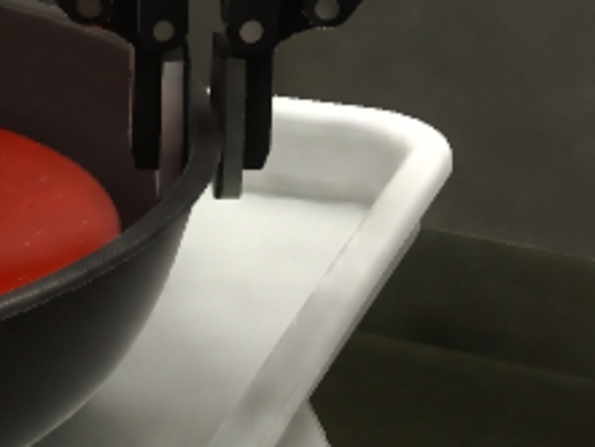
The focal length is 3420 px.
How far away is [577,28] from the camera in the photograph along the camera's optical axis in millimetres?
2553

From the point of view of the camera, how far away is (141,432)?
85.0cm

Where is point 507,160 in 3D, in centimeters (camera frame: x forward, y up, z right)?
(261.2, 4.8, 16.1)

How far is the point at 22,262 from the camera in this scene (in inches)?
33.57

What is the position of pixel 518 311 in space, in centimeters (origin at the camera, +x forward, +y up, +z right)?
(263.3, -6.8, 17.0)

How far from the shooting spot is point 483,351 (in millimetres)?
2657

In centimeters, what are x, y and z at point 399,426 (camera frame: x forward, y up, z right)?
(253.3, -15.1, 7.6)

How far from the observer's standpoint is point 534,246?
2614 mm

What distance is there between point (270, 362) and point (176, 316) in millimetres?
92

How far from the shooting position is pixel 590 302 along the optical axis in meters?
2.607

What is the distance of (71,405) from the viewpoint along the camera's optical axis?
78.4 centimetres

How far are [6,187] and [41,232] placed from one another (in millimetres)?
36

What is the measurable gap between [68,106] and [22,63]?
0.88 inches

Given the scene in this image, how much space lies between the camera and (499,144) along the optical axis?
2.610 metres

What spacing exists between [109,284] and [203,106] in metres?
0.097

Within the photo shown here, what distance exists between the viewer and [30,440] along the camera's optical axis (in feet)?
2.550

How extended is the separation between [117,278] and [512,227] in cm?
187.5

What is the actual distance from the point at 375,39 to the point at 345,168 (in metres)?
1.635
